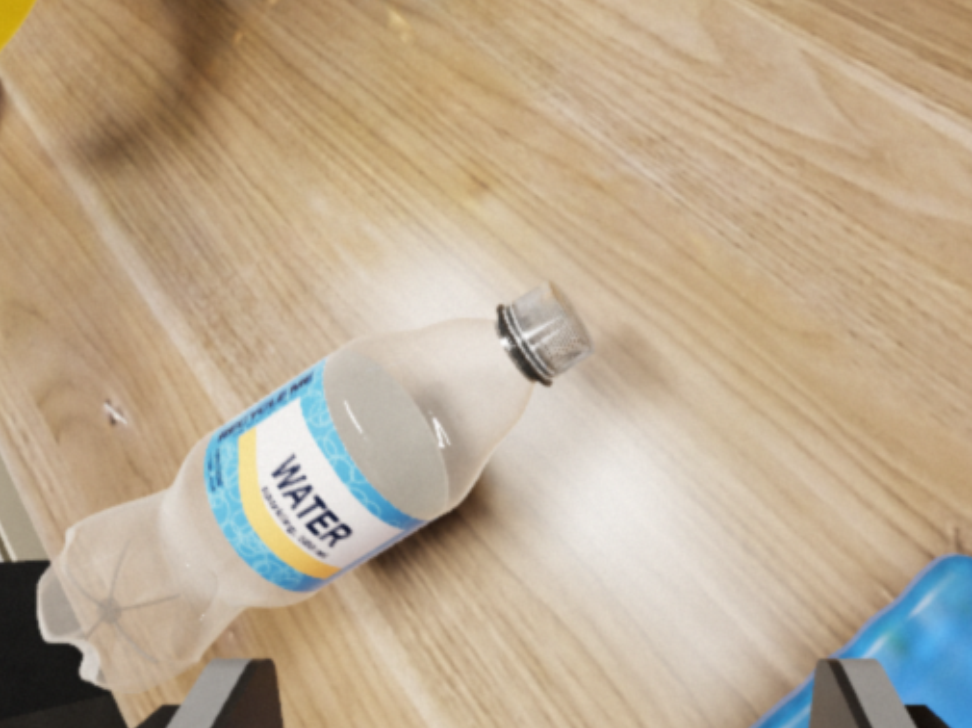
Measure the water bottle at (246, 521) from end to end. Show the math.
Real size ~ 18.3 cm
Opposite edges: (52, 643), (521, 349)
Size in the image = sqrt((521 - 52)**2 + (643 - 349)**2) = 554 px
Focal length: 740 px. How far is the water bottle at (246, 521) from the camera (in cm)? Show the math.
Depth = focal length * real size / size in the image = 740 * 18.3 / 554 = 24.4 cm
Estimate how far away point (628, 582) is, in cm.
25.6
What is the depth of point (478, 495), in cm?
28.2
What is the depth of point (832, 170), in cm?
27.2
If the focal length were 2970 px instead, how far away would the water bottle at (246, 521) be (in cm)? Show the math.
Depth = focal length * real size / size in the image = 2970 * 18.3 / 554 = 98.1 cm
